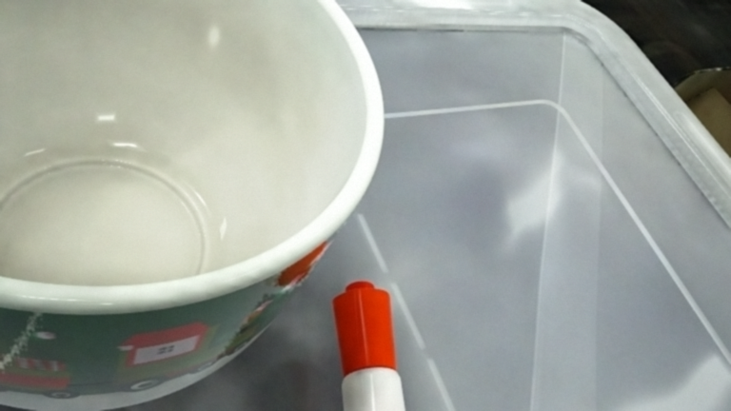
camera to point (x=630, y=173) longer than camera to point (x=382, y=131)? Yes
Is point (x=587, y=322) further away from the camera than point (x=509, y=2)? No
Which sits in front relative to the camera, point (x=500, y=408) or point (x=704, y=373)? point (x=500, y=408)
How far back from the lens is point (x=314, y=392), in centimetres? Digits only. 18.6
